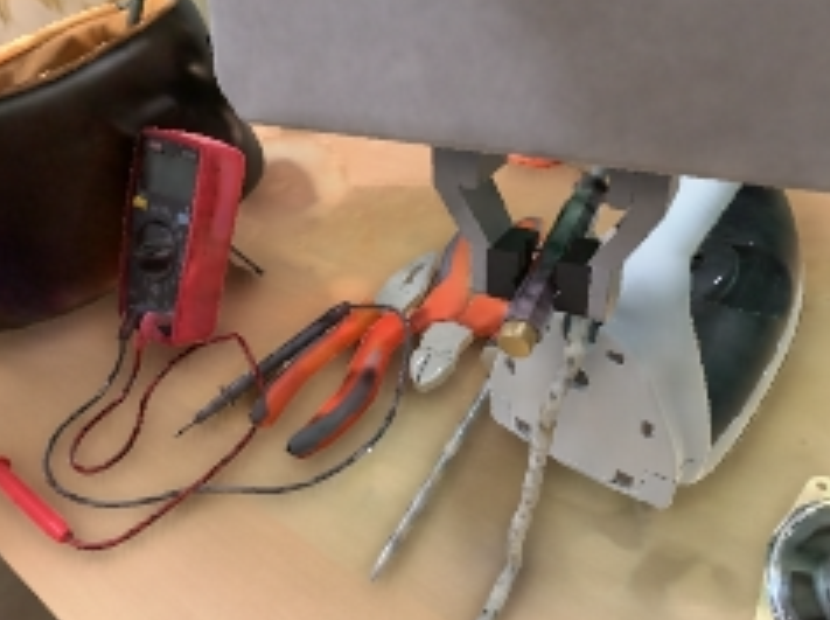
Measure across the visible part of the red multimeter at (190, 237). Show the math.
Actual span ≈ 12.8 cm
Edge pixels: (190, 133), (190, 343)
Span in pixels = 343 - 133 = 210 px
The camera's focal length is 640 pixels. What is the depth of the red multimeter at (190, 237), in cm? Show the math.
Distance = focal length · actual span / span in pixels = 640 · 12.8 / 210 = 39.0 cm
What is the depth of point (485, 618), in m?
0.262
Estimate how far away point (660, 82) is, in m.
0.132
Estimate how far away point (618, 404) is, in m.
0.246
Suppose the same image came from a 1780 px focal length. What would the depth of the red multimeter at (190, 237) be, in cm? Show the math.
Distance = focal length · actual span / span in pixels = 1780 · 12.8 / 210 = 108.5 cm
